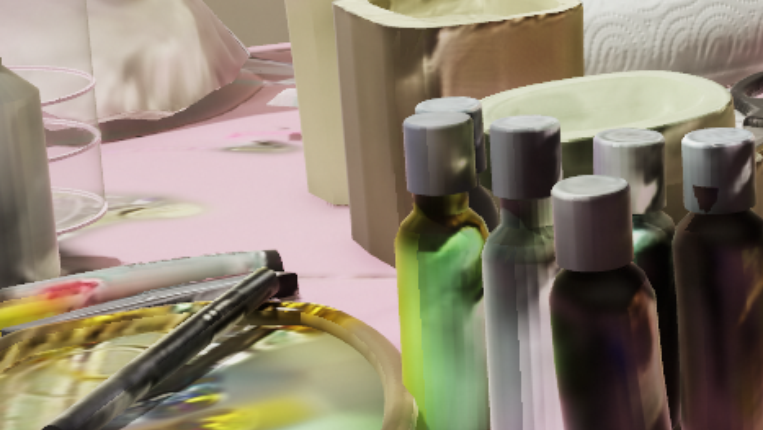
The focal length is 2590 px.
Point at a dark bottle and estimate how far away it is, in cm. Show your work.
Position in the image: (606, 365)
Edges: (555, 378), (661, 365)
Span in the image = sqrt((661 - 555)**2 + (378 - 365)**2) = 107 px
Physical span ~ 2.9 cm
Distance from the camera = focal length * physical span / span in the image = 2590 * 2.9 / 107 = 70.2 cm
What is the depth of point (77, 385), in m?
0.793
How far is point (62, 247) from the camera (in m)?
0.987
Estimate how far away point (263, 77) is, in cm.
128.8
